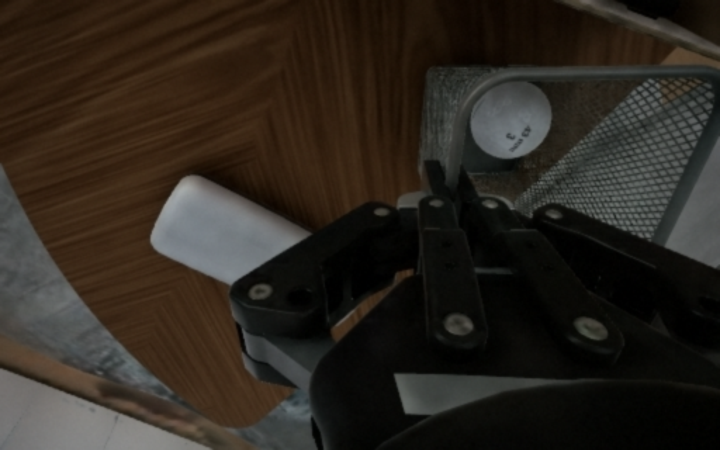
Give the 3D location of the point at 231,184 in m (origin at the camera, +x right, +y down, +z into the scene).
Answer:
(-0.090, -0.028, 0.271)

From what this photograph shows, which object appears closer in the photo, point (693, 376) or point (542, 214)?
point (693, 376)

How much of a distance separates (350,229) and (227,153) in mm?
176

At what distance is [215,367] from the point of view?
36.9 cm

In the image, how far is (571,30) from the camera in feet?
0.78

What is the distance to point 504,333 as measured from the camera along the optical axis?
82 millimetres

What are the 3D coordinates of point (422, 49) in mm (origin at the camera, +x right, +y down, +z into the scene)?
(38, -106, 235)

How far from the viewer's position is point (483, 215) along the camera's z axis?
0.394 feet

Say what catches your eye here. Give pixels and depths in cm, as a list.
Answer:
- grey mesh basket (456, 141): 13.3 cm

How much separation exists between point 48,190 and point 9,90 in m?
0.07

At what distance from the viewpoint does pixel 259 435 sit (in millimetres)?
1319

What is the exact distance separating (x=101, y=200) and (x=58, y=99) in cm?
6.9

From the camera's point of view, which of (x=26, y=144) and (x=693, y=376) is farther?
(x=26, y=144)

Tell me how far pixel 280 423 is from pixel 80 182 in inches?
48.63

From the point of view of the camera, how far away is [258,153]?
0.857ft

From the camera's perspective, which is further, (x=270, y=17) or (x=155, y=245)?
(x=155, y=245)

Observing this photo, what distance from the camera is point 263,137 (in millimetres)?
255

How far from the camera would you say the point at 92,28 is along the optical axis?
21.5 cm
